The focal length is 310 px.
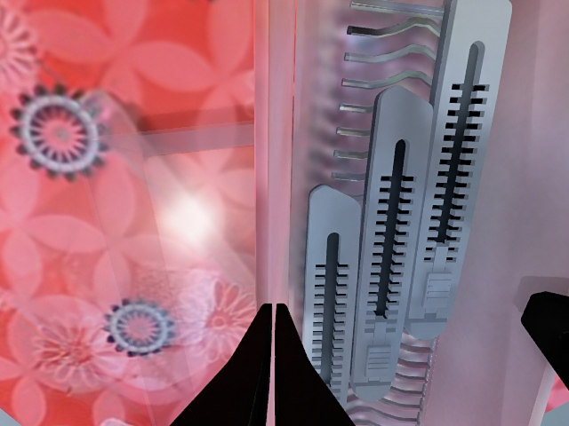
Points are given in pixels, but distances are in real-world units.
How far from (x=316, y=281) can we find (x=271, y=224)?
0.048m

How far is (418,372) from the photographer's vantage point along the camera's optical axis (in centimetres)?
17.6

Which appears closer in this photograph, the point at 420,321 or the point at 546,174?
the point at 546,174

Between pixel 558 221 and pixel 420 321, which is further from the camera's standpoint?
pixel 420 321

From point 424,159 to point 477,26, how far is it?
51 mm

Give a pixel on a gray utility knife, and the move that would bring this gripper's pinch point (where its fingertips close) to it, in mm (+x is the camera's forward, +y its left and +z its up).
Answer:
[337, 295], offset (36, -28, -3)

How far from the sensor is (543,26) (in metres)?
0.113

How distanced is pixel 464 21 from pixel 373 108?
4.3cm

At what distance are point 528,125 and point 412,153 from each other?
4.5 cm

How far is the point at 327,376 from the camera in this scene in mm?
159

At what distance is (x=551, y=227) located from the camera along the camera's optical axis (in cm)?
11.5

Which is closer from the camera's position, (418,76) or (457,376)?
(418,76)

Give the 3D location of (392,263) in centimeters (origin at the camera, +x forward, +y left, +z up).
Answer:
(14.1, -5.0, -2.3)

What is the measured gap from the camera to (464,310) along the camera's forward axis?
154 mm

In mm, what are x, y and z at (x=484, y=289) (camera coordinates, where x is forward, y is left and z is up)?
(143, -94, -36)

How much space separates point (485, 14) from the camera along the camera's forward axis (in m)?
0.113

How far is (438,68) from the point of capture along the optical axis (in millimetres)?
122

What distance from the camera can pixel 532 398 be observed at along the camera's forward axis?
0.125 metres
